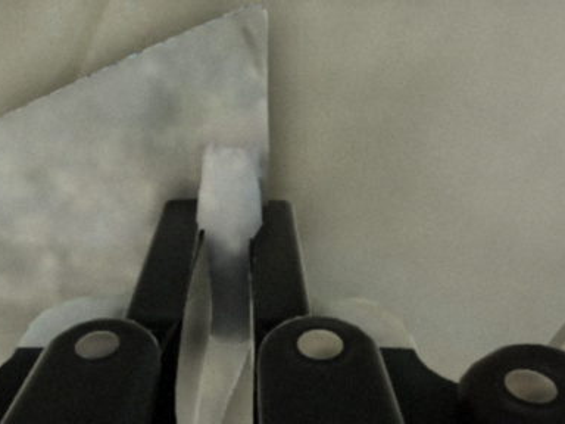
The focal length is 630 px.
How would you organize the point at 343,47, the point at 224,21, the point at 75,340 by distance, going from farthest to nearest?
the point at 343,47
the point at 224,21
the point at 75,340

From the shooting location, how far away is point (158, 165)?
0.098 metres

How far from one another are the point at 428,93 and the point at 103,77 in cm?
5.5

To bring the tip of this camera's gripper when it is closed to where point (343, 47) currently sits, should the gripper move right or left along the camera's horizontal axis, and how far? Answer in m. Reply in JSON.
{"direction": "right", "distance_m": 0.019}

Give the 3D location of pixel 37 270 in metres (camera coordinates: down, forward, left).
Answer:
(0.010, 0.111, 0.044)

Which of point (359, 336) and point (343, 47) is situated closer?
point (359, 336)

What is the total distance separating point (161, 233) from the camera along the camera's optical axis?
89mm

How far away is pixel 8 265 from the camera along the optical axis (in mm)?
111

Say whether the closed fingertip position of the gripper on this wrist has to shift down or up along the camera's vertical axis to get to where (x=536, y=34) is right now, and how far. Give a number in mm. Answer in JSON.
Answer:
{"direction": "up", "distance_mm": 37}

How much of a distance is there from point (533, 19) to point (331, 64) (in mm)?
34

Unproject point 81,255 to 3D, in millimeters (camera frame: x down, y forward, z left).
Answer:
(8, 108, 35)

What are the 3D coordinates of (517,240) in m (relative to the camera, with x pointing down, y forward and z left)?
(0.006, 0.123, -0.046)

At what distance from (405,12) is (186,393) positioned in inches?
2.80

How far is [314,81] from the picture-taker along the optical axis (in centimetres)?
10.9

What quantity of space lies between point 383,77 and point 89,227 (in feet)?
0.186

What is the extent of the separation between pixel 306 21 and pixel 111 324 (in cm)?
6.3

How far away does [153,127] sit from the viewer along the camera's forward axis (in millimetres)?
95

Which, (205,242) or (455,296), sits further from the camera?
(455,296)

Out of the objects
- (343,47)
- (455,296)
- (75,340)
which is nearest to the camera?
(75,340)

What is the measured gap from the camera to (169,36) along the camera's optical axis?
0.104 meters

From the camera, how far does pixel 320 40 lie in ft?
0.348

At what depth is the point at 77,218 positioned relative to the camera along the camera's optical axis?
105mm

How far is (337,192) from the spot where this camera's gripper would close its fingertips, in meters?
0.024

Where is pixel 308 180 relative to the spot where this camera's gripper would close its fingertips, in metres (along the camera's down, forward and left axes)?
(-0.013, 0.009, -0.013)

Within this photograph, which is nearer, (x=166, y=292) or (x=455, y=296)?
(x=166, y=292)

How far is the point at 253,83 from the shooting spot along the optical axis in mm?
89
